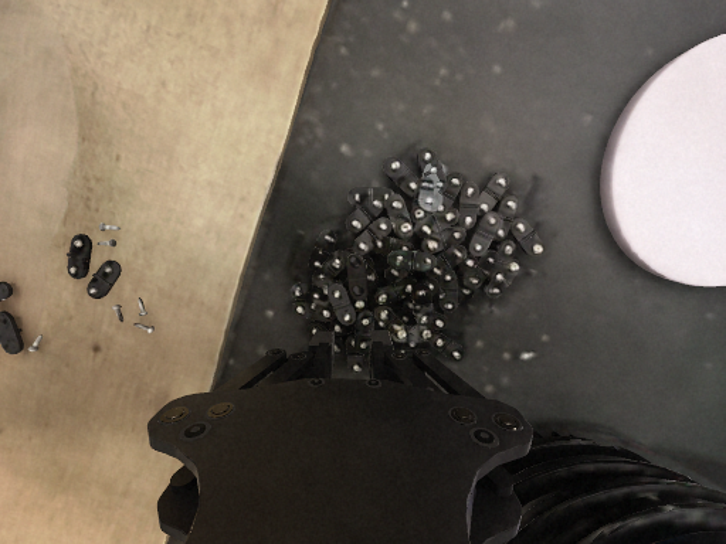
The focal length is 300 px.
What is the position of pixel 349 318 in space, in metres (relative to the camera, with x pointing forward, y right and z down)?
(0.153, -0.007, 0.024)

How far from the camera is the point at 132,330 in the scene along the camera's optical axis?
0.527ft

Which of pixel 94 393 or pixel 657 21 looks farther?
pixel 94 393

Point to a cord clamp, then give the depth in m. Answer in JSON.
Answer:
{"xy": [421, 160], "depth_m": 0.146}

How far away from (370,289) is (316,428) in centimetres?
9.8

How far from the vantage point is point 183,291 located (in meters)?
0.154

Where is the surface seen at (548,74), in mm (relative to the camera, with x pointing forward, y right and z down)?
(142, 88, -94)

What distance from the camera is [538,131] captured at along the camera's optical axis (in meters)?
0.146

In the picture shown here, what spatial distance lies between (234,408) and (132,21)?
17.4cm

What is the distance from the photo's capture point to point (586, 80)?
0.142m

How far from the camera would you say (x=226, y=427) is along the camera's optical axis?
0.068 m

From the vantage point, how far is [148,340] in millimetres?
161

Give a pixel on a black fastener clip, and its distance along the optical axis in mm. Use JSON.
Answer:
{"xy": [451, 261], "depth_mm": 151}

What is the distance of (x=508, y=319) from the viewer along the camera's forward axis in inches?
6.45

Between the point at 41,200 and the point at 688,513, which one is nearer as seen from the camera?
the point at 688,513

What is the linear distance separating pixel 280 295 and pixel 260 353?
0.119 ft

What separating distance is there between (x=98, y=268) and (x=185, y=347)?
0.059 meters

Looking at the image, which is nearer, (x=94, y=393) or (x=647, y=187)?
(x=647, y=187)

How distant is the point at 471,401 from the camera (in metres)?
0.079
